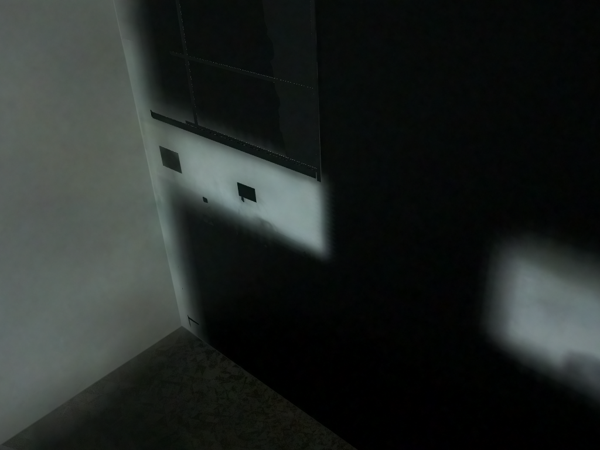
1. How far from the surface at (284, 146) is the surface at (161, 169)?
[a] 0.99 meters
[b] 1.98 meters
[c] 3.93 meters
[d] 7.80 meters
a
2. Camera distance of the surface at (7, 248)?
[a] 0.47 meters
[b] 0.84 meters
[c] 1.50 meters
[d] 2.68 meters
d
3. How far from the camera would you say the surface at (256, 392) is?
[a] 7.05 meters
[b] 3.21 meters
b
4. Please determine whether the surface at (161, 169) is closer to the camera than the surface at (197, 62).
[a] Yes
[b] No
b
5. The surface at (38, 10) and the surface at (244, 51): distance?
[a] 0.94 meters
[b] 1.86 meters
a
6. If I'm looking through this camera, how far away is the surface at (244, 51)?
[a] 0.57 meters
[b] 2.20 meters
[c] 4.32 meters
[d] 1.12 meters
b
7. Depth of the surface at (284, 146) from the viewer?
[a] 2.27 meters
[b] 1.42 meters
a
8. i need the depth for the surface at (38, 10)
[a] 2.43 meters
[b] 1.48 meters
a
